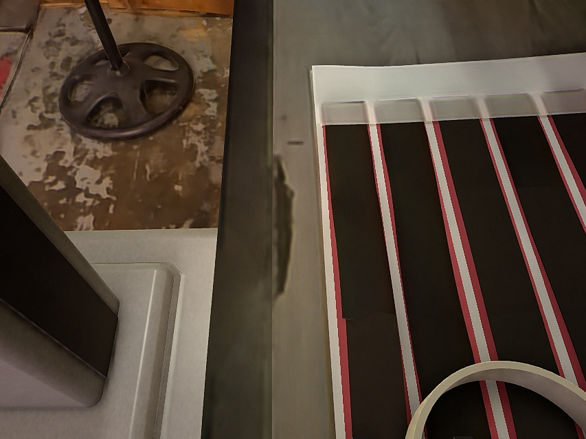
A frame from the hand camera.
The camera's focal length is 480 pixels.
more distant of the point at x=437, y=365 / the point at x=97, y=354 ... point at x=97, y=354
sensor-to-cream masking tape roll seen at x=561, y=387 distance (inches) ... 7.8
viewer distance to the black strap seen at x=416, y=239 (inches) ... 10.2
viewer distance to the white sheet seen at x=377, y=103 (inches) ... 12.3
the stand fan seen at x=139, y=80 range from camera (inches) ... 56.9
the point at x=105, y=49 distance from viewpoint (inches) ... 53.6
